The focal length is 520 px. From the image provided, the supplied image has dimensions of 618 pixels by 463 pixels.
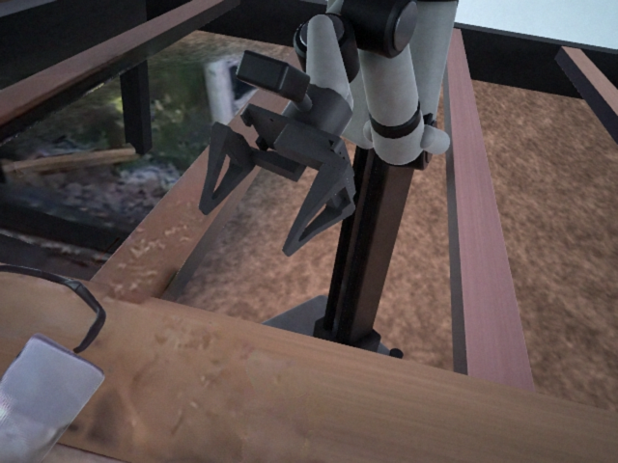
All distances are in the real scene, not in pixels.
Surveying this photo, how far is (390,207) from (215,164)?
31.69 inches

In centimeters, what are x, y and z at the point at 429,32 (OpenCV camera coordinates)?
(16.1, -26.7, 69.9)

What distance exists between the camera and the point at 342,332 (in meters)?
1.42

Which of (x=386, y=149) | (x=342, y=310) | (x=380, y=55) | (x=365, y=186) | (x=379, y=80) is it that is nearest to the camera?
(x=380, y=55)

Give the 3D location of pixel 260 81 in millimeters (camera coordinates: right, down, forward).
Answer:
(-36, -109, 380)

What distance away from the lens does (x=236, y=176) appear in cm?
49.6

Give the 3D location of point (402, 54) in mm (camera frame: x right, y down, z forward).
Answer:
(96, -182, 536)

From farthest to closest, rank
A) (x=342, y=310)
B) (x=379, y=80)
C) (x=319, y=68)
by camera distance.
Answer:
(x=342, y=310)
(x=379, y=80)
(x=319, y=68)

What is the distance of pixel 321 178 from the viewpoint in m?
0.42

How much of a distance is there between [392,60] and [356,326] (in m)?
0.99

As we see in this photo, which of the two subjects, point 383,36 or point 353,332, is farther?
point 353,332

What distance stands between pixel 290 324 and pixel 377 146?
1.01 m

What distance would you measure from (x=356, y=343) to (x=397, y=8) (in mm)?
1109

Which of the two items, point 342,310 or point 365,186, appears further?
point 342,310

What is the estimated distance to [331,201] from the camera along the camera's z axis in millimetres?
444

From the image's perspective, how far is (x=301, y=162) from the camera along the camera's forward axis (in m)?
0.45

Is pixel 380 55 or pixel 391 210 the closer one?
pixel 380 55

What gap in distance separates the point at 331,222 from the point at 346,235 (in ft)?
2.78

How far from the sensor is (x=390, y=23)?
18.85 inches

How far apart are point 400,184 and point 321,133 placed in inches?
30.88

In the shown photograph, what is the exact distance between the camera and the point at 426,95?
0.73m

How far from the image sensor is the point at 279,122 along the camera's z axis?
452 millimetres

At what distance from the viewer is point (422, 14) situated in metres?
0.69
